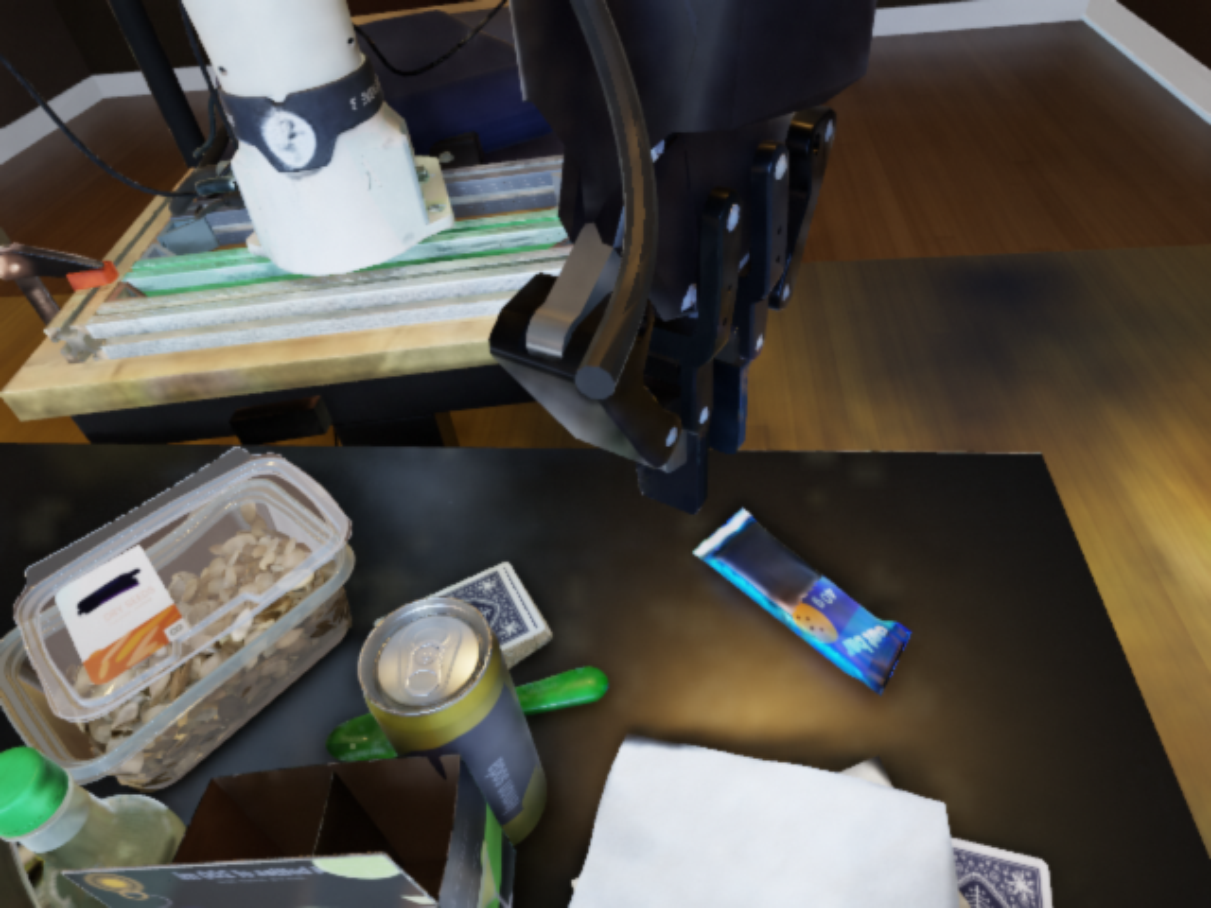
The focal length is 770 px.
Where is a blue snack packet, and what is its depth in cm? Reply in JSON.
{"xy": [780, 568], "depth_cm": 48.3}
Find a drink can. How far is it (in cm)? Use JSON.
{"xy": [441, 689], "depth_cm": 30.1}
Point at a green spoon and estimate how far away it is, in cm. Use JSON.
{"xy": [536, 700], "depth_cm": 44.1}
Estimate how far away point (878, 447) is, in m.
1.614
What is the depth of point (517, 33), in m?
0.151
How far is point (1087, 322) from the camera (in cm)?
185.1
